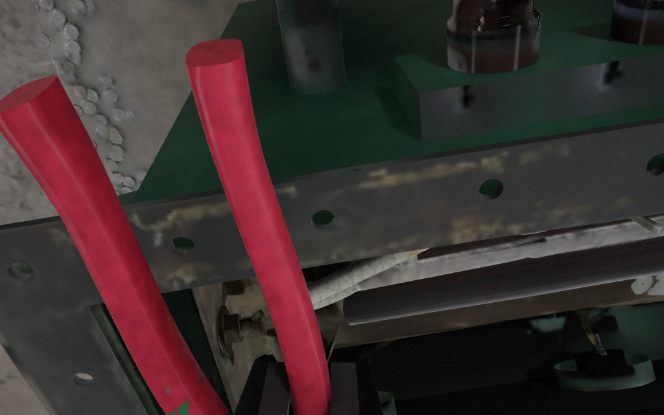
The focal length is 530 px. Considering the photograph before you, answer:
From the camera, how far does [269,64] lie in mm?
521

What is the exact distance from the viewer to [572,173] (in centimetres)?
20.9

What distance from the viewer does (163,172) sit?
12.88 inches

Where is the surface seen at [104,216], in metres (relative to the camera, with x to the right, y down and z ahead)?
(-0.046, 0.002, 0.108)

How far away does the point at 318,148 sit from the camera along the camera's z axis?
12.82 inches

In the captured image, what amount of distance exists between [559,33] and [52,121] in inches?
13.74

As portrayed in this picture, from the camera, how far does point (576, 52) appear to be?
31.7cm

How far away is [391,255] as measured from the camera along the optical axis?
0.332 m

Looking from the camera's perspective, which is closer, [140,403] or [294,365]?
[294,365]

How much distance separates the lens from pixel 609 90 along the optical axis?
30.3 cm

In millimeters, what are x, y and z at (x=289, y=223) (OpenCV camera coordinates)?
(-17, 6, 213)

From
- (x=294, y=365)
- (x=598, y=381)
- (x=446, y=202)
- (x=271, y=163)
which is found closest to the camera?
(x=294, y=365)

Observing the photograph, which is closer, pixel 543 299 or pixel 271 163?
pixel 271 163

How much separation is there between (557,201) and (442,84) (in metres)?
0.114

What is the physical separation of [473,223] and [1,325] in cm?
20.8

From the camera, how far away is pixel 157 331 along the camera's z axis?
12.5 centimetres

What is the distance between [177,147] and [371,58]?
8.38 inches

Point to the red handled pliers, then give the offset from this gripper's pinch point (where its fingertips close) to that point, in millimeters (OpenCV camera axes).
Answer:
[146, 321], offset (-36, -30, -40)
